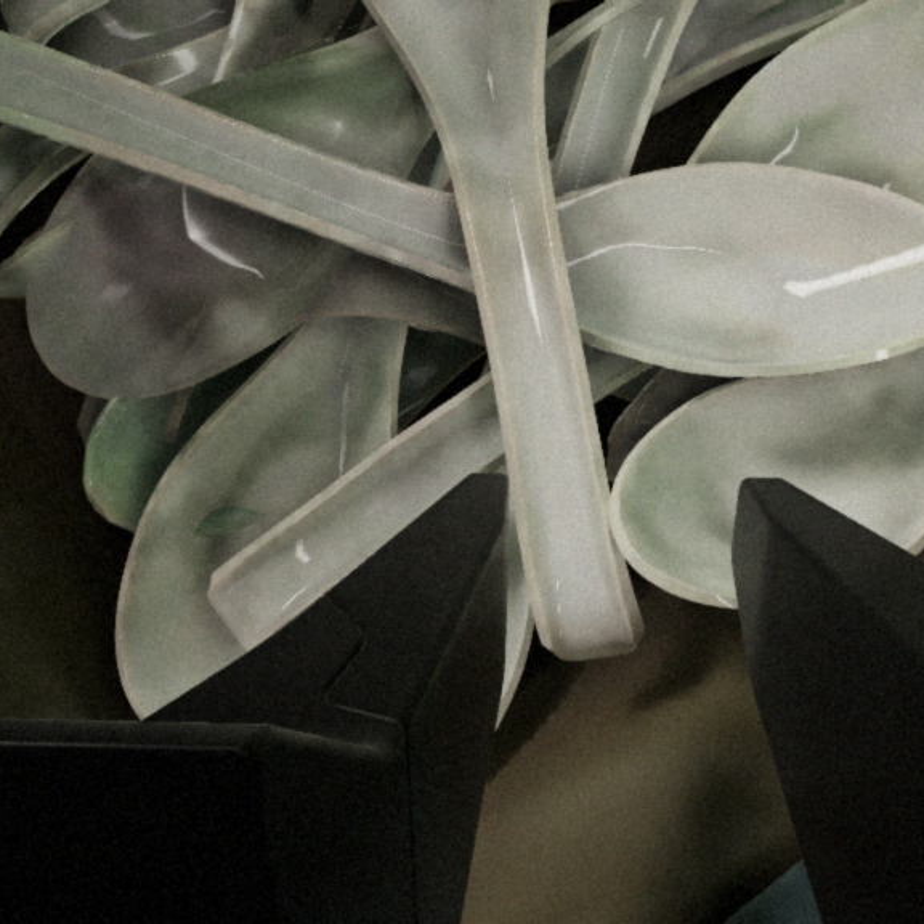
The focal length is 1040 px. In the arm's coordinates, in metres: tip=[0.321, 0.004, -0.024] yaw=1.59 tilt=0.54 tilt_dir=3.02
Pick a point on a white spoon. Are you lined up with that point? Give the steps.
White spoon: pixel (467, 48)
Where the gripper would land: (575, 524)
Error right in the picture ≈ -0.017 m
Error up in the picture ≈ 0.075 m
Picture right, in the arm's axes = (cos(yaw), sin(yaw)) = (cos(1.59), sin(1.59)) = (-0.019, 1.000)
Picture up, in the arm's axes = (-sin(yaw), cos(yaw)) = (-1.000, -0.019)
Move = error right * picture right + error up * picture up = -0.017 * (-0.019, 1.000) + 0.075 * (-1.000, -0.019) = (-0.075, -0.018) m
New position = tip + move = (0.321, 0.004) + (-0.075, -0.018) = (0.246, -0.014) m
Distance to move = sqrt((-0.075)^2 + (-0.018)^2) = 0.077 m
Lined up (within 0.02 m)? 0.077 >= 0.02, so no
